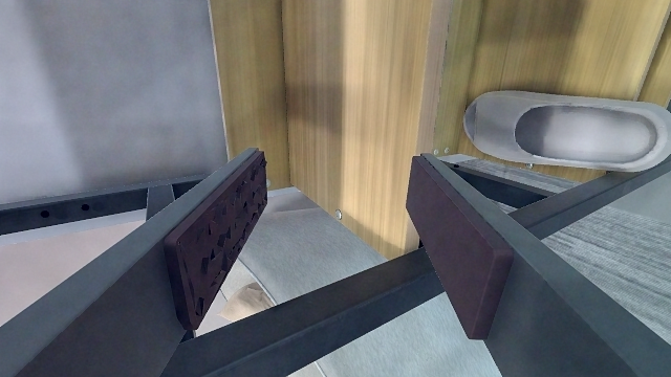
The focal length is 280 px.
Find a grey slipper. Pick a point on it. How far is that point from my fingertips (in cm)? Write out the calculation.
Where the fingertips would meet: at (338, 179), depth ≈ 9.6 cm
Grey slipper: at (641, 139), depth ≈ 34.1 cm
Ahead = object depth - fingertip depth = 34.1 - 9.6 = 24.5 cm
Right of the fingertips ≈ 37.3 cm
Down from the fingertips ≈ -5.7 cm
Straight-line distance = √(ahead² + right² + down²) = √(24.5² + 37.3² + (-5.7)²) = 45.0 cm
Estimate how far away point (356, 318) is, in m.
0.156
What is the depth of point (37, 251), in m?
0.868
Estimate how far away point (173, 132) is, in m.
0.356
